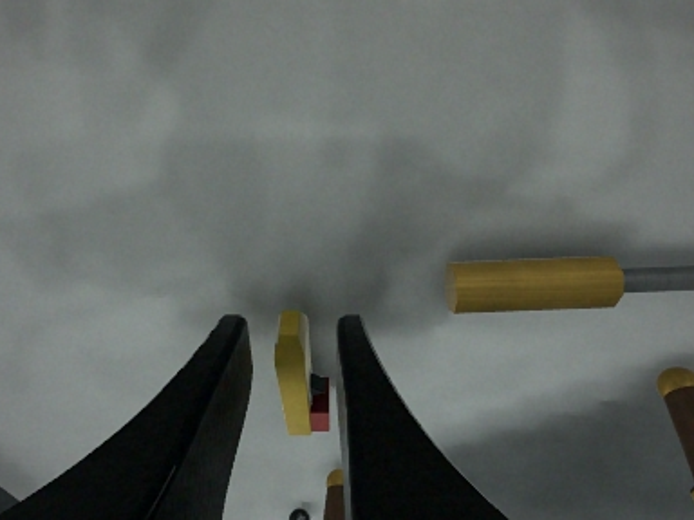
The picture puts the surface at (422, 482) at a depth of 6.6 cm.
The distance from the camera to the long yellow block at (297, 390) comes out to 12.6 cm.
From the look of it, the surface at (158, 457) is 7.0 cm from the camera.
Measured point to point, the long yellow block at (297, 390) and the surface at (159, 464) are 6.0 cm apart.
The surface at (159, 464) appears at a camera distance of 6.8 cm.
